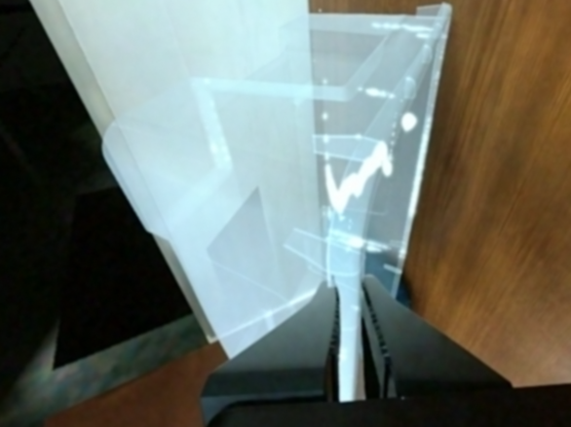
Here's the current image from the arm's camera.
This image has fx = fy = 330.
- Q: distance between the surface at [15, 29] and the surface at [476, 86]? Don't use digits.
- sixty-three centimetres
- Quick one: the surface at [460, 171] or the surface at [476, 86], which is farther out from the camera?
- the surface at [460, 171]
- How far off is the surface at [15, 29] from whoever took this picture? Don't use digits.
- fifty-one centimetres
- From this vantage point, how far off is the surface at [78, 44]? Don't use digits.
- fifty centimetres
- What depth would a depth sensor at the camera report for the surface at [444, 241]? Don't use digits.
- forty-two centimetres
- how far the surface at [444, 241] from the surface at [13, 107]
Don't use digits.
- sixty-eight centimetres
